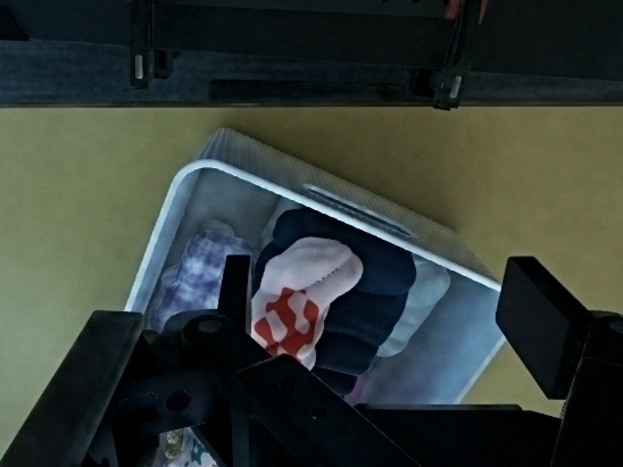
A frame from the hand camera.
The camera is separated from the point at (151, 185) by 56.9cm.
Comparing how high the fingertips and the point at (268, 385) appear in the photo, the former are higher.
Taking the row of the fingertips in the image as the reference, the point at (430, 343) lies below it.
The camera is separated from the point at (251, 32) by 48.9cm.
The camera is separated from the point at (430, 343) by 56.0cm.
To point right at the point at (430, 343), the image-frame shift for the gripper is down.
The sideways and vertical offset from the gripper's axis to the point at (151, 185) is 15.1cm to the left and 9.4cm down.
